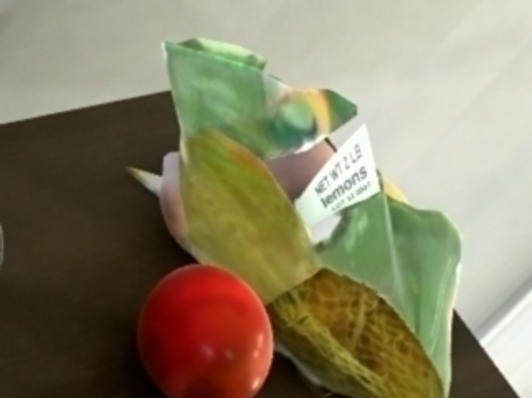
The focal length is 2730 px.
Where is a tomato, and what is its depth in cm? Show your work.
Position in the image: (185, 319)
Opposite edges: (137, 338), (272, 334)
Span in pixels = √((272 - 137)² + (338 - 334)²) = 135 px
Physical span ≈ 6.1 cm
Distance = focal length · physical span / span in pixels = 2730 · 6.1 / 135 = 123.4 cm
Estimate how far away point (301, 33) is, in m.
1.77
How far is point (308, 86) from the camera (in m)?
1.86
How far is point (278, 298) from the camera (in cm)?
129.5
